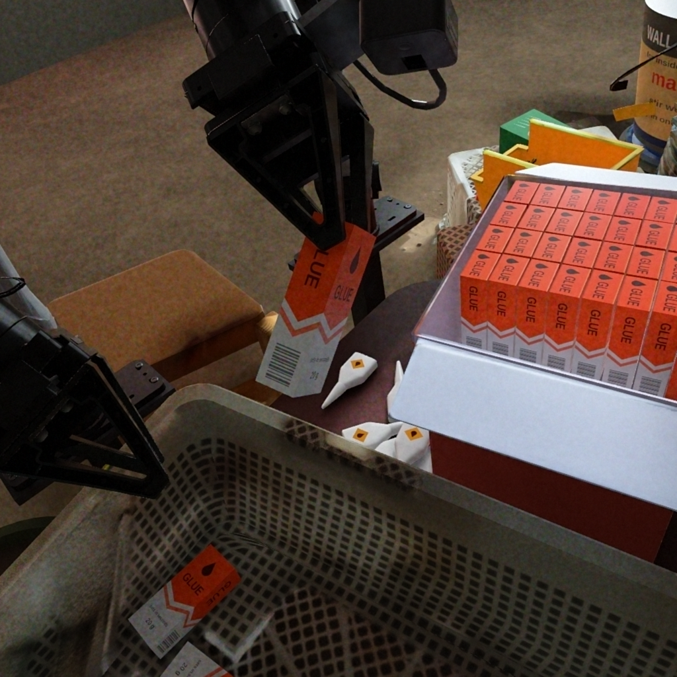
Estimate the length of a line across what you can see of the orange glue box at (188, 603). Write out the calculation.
Actual size: about 4.4 cm
Endpoints: (168, 582), (202, 618)
Size in pixels = sqrt((202 - 168)^2 + (618 - 582)^2) = 50 px
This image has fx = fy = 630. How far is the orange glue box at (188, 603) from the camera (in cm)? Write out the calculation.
Distance from the camera = focal length * actual size / size in pixels = 630 * 4.4 / 50 = 55.4 cm
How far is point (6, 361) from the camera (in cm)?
32.8
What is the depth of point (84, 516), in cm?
47.6
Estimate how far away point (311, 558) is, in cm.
58.8
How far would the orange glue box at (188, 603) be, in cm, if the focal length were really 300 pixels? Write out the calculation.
Distance from the camera = focal length * actual size / size in pixels = 300 * 4.4 / 50 = 26.4 cm
